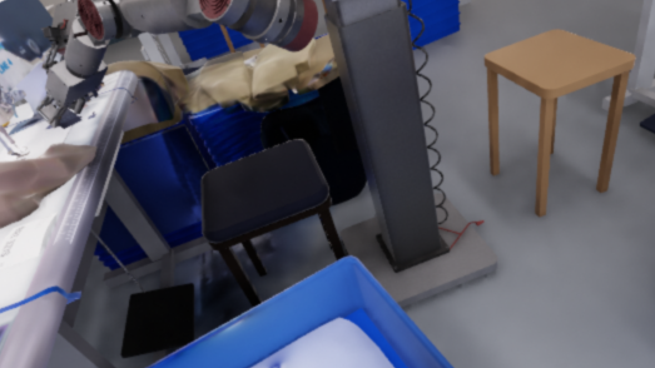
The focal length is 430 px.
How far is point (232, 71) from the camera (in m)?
1.708
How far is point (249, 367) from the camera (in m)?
1.044
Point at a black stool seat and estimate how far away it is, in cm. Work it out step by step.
Location: (288, 177)
Endpoints: (201, 211), (319, 167)
Apparent span = sqrt((319 - 201)**2 + (211 - 167)**2) = 126 px
Real span ~ 34.3 cm
Depth = focal length * real span / apparent span = 430 * 34.3 / 126 = 117.1 cm
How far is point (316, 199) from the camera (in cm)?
110.2
